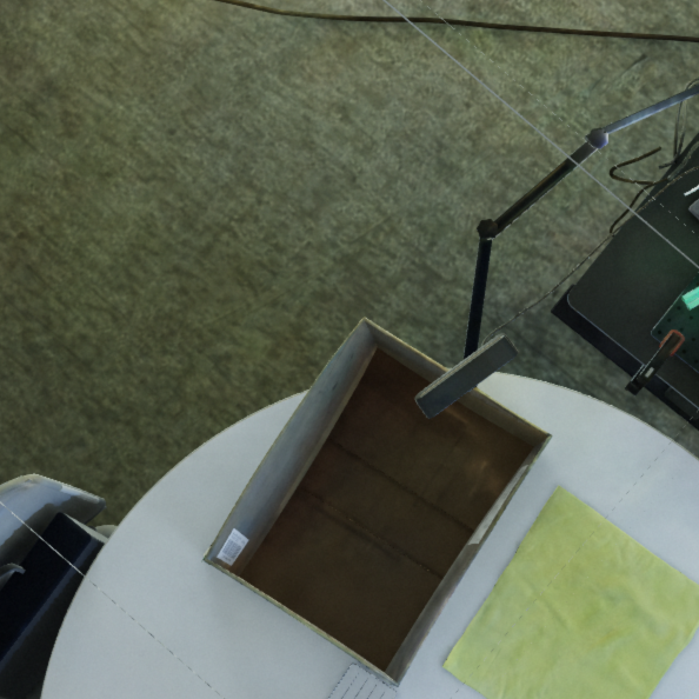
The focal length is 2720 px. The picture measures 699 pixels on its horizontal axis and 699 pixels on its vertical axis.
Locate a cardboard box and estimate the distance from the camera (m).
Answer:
(398, 519), 4.512 m

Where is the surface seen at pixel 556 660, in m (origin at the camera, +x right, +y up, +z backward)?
(0.341, -0.514, -4.490)

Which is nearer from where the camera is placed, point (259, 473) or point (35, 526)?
point (259, 473)

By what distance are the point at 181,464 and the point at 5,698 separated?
526 mm

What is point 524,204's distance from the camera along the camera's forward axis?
164.30 inches

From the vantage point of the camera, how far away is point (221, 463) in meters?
4.530

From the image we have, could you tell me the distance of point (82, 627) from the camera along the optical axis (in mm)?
4504

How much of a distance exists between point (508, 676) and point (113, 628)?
659 mm

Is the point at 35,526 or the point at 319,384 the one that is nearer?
the point at 319,384

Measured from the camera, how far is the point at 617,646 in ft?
14.741

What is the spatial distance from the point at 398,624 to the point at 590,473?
0.406 m

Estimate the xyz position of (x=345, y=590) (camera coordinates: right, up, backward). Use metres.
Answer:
(-0.007, -0.398, -4.498)

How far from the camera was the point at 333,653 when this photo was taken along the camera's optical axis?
4.498m

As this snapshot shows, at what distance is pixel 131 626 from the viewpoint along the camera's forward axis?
14.777 ft

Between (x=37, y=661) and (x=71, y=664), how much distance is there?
0.607ft

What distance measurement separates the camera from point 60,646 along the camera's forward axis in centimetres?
450.1

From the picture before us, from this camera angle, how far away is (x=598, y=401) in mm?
4537
